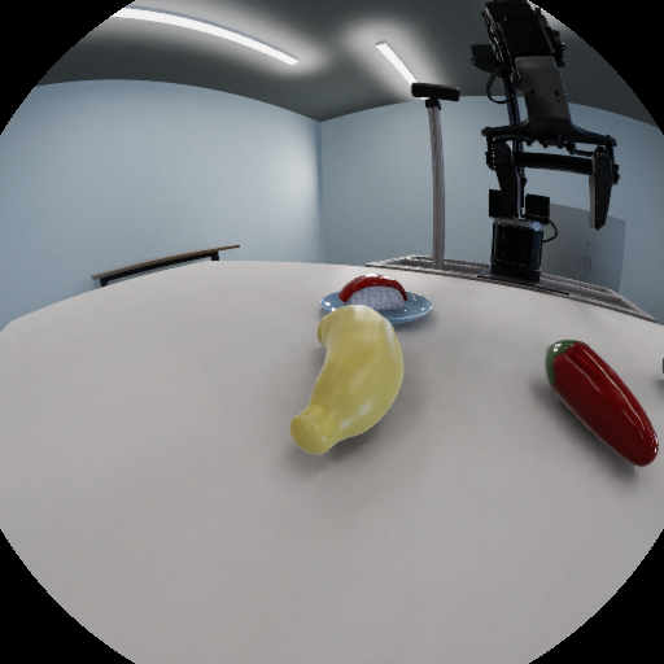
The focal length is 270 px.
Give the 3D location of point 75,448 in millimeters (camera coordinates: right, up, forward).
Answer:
(-110, -50, 68)

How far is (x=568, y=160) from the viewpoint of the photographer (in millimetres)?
95

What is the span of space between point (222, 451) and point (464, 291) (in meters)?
0.304

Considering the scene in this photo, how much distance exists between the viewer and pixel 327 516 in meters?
0.059

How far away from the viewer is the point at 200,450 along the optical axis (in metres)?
0.081

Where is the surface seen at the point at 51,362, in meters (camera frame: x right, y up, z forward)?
(-0.245, -0.027, 0.137)

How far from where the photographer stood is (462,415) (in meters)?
0.094

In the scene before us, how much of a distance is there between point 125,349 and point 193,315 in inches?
3.19

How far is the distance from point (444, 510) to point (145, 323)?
10.84 inches

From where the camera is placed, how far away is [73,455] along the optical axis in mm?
64

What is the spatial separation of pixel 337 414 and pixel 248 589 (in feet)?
0.175

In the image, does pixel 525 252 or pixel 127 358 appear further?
pixel 525 252

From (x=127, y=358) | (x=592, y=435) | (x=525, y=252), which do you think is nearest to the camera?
(x=592, y=435)

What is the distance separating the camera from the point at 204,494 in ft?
0.208

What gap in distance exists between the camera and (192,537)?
4.9 centimetres

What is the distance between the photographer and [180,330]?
0.197 meters

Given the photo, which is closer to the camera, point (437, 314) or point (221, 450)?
point (221, 450)
